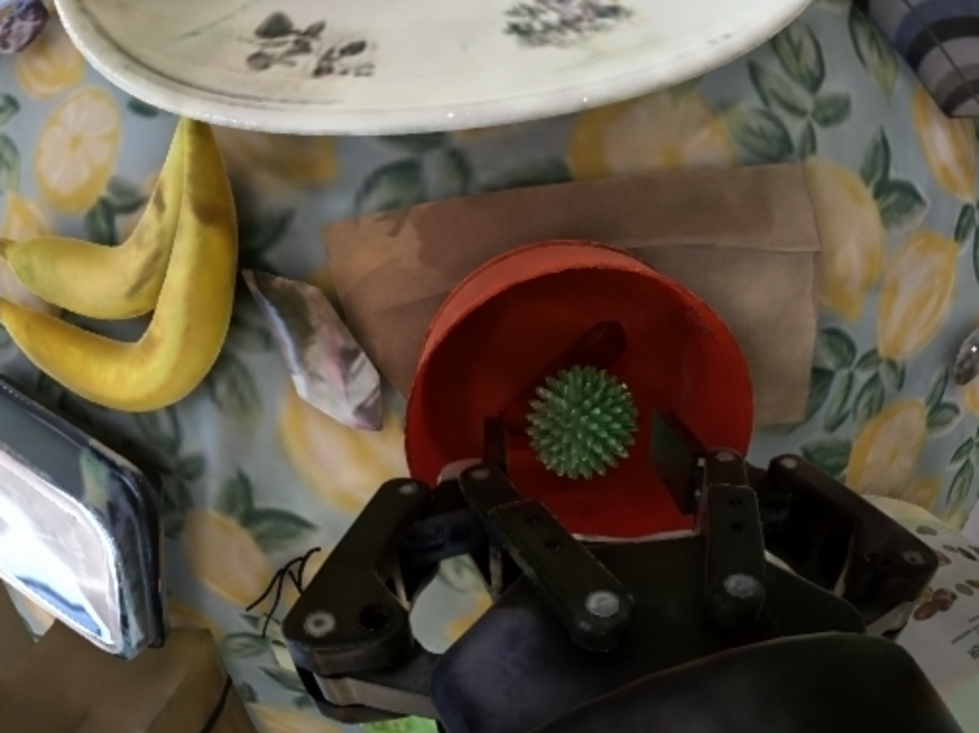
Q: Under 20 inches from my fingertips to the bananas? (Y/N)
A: Y
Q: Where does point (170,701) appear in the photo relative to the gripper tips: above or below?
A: below
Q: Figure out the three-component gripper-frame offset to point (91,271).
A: 8 inches left, 3 inches up and 1 inch forward
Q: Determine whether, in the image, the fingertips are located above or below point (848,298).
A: below
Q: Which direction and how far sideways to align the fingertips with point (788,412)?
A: 5 inches right
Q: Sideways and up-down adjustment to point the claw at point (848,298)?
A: 6 inches right and 2 inches up
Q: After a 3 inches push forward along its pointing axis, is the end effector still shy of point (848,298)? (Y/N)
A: N
